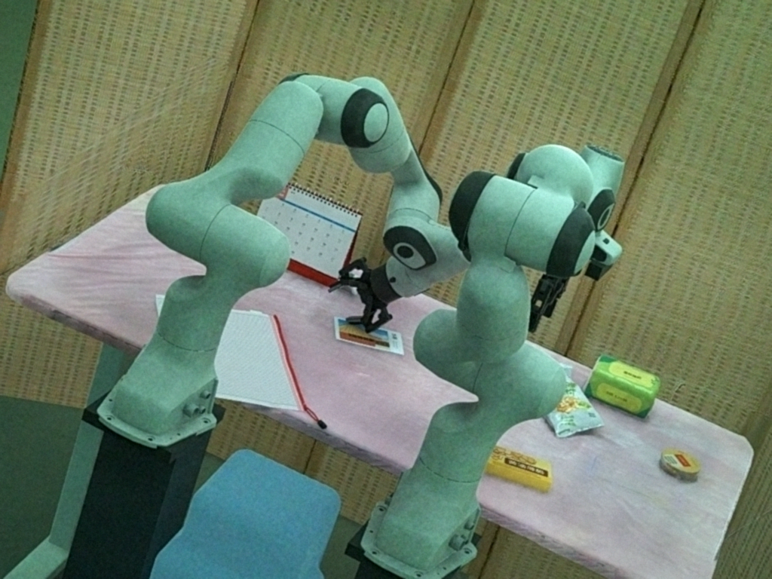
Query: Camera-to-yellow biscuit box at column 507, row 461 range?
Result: 3.31 meters
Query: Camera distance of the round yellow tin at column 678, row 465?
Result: 3.51 meters
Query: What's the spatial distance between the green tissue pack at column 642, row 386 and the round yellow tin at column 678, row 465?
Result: 0.22 meters
